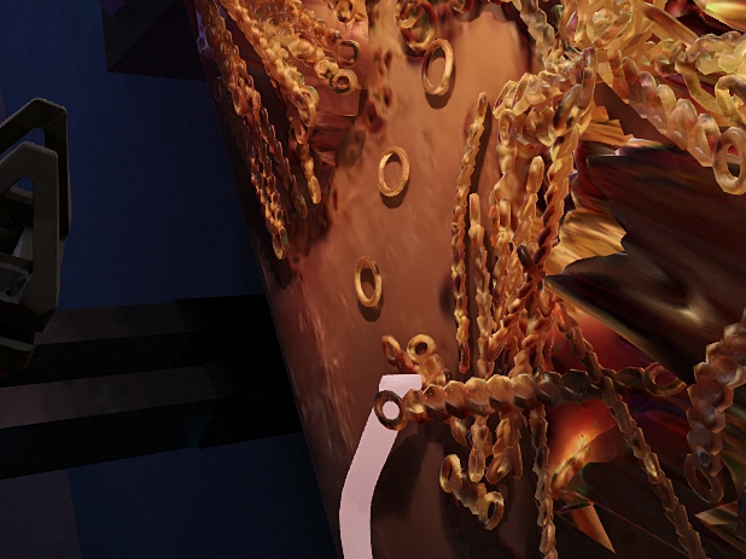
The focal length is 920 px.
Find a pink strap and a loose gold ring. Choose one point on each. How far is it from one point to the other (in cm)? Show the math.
Pink strap: pixel (365, 464), depth ≈ 52.5 cm
Loose gold ring: pixel (362, 262), depth ≈ 53.7 cm
Gap in the image plane ≈ 11.4 cm
Depth gap = 53.7 − 52.5 = 1.2 cm
Distance = √(gap in the image plane² + depth gap²) = √(11.4² + 1.2²) = 11.5 cm
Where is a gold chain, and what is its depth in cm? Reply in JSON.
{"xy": [488, 367], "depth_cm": 44.7}
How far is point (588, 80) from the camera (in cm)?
29.9
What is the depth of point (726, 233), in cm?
29.5
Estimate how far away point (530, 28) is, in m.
0.425
